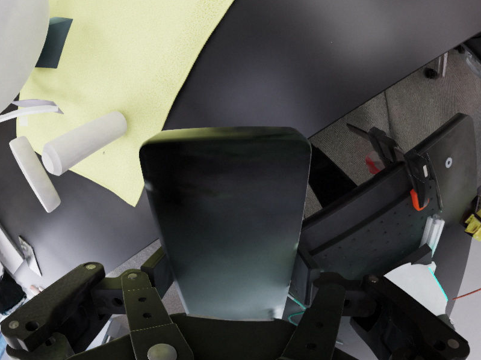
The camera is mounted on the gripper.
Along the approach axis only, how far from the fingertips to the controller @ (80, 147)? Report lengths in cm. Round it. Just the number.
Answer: 4
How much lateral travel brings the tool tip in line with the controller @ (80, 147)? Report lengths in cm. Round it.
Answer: left 16
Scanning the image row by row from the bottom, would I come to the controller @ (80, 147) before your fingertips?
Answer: no
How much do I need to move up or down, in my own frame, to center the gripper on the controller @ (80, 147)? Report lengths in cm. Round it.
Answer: up 8
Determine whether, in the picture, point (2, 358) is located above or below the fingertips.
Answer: below
